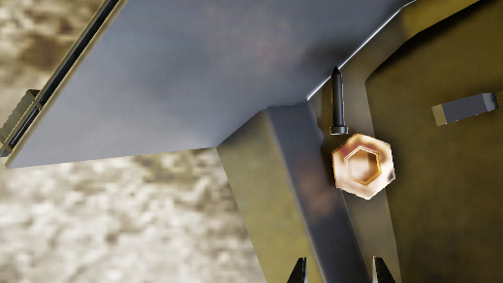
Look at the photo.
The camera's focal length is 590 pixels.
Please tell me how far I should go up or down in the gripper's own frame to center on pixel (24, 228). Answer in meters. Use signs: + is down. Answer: 0.046
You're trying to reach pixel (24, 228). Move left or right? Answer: left
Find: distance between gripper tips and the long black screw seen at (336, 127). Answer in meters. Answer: 0.091
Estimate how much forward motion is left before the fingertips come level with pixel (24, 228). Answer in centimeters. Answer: 7.2
